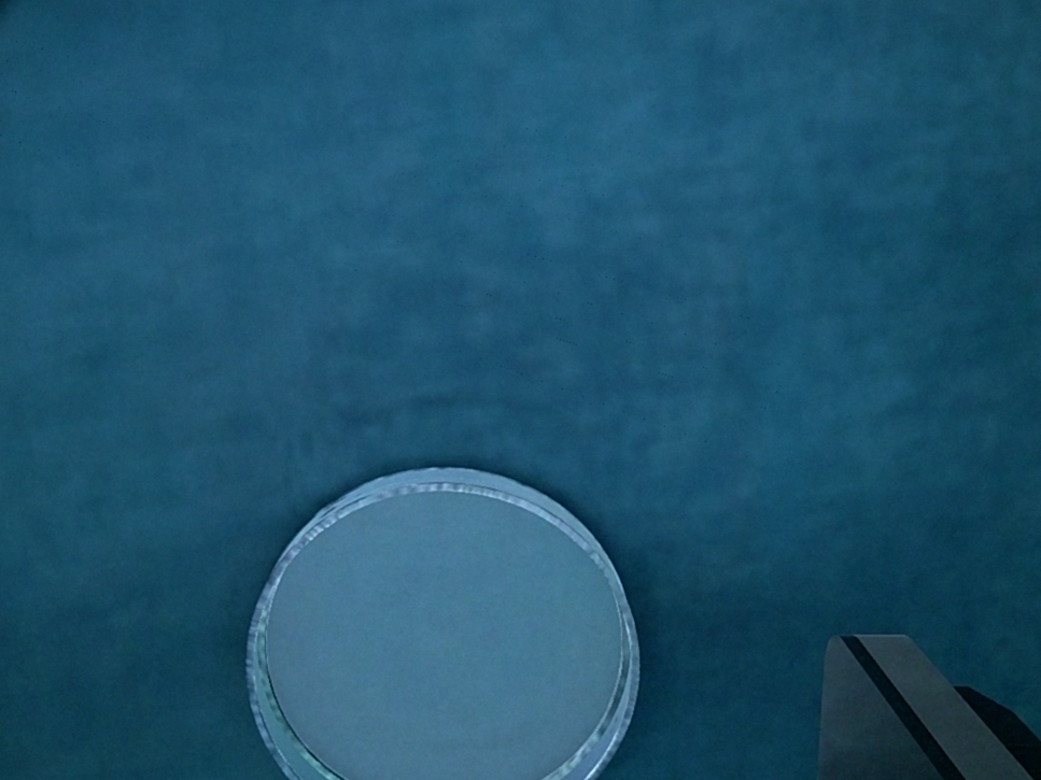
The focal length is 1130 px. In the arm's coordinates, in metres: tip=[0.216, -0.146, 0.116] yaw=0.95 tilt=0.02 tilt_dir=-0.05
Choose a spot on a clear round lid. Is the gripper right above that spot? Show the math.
Clear round lid: pixel (452, 582)
Where the gripper would land: (427, 513)
Offset right in the picture ≈ 0.005 m
Offset up in the picture ≈ -0.012 m
Picture right, in the arm's axes = (cos(yaw), sin(yaw)) = (cos(0.95), sin(0.95)) = (0.582, 0.813)
Picture up, in the arm's axes = (-sin(yaw), cos(yaw)) = (-0.813, 0.582)
Move = offset right × picture right + offset up × picture up = 0.005 × (0.582, 0.813) + (-0.012) × (-0.813, 0.582) = (0.013, -0.003) m
Target = tip + move = (0.216, -0.146) + (0.013, -0.003) = (0.229, -0.149) m
Distance to move = √(0.013² + (-0.003)²) = 0.013 m
Lined up (within 0.02 m)? 0.013 < 0.02, so yes
